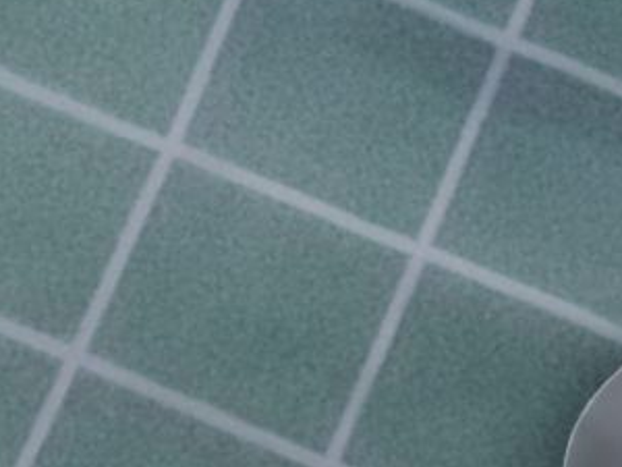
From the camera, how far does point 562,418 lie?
15.2 cm

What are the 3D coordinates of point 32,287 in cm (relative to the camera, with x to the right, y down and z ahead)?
(-4.7, 0.9, 16.4)

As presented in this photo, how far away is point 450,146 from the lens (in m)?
0.159

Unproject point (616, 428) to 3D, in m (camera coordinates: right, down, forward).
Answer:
(0.047, 0.030, 0.137)

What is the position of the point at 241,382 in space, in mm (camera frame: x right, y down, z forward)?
(-12, 25, 158)

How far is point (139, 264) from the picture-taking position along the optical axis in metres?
0.163

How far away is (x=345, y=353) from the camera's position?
0.517ft

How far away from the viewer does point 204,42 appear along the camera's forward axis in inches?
6.55

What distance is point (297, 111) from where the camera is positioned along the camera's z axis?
164mm

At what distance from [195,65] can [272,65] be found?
13 millimetres

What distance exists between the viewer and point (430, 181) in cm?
15.9

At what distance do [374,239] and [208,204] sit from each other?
0.096 feet

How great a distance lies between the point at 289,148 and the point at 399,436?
0.053 m

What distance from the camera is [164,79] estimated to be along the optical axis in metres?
0.167

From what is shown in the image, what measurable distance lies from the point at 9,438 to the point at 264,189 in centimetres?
6.0

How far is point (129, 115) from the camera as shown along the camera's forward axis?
0.548 ft
